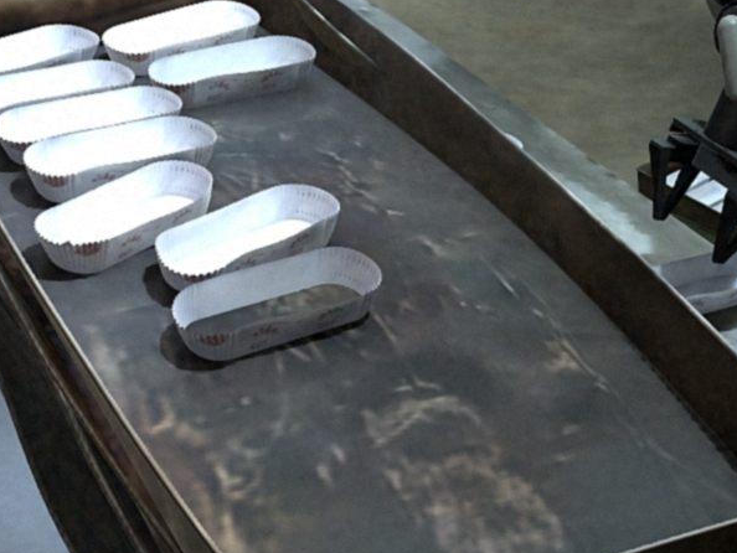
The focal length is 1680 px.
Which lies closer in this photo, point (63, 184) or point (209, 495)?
point (209, 495)

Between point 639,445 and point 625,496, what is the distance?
0.049m

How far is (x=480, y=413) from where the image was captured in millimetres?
1077

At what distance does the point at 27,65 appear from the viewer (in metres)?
1.468

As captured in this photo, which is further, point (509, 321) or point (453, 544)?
point (509, 321)

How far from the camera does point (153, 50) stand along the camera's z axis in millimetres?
1440

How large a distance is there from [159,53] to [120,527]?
48.4cm

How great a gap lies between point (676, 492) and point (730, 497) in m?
0.032

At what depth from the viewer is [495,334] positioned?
3.759 feet

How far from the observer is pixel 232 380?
42.57 inches

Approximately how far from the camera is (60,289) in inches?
45.29

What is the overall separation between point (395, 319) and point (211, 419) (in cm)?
16.5

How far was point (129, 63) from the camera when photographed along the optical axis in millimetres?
1444

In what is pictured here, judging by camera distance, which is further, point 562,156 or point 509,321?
point 562,156

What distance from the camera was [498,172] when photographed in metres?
1.279

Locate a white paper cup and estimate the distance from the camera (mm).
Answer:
(278,67), 1417 mm

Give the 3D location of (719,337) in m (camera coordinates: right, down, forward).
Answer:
(0.219, 0.038, 1.066)

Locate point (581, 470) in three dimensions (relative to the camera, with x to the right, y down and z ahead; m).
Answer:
(0.130, 0.119, 1.042)
